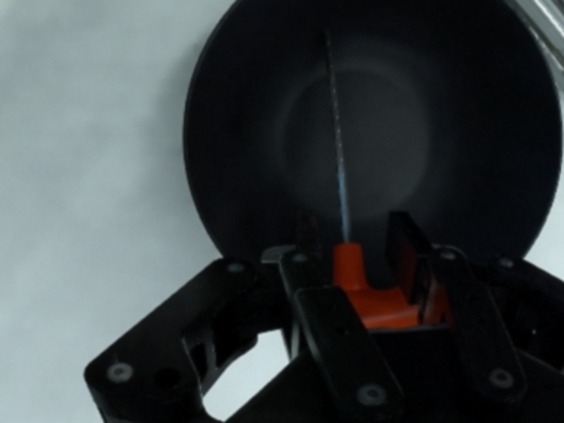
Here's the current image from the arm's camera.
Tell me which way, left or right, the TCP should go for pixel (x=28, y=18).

Left.

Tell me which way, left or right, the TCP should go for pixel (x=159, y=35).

Left.

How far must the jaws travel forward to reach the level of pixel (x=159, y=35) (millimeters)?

Approx. 84 millimeters.

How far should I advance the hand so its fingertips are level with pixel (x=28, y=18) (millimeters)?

Approx. 71 millimeters.

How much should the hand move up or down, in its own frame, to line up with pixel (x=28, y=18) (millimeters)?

Up: 103 millimeters.

